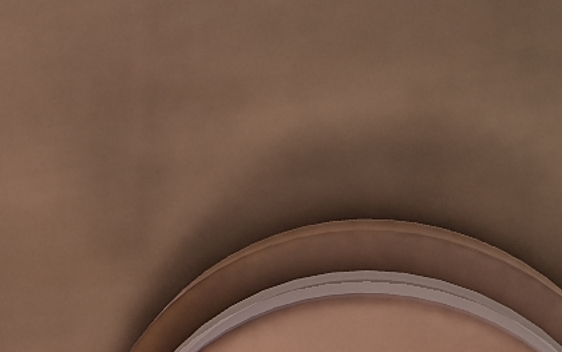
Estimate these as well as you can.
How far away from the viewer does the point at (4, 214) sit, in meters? 0.126 meters.
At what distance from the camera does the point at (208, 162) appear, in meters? 0.117 meters.
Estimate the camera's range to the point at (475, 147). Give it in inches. 4.3 inches.
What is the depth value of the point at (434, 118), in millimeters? 109 millimeters.
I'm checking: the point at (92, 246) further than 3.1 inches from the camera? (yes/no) Yes.
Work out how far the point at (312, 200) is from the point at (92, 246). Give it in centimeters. 4.2 centimeters.
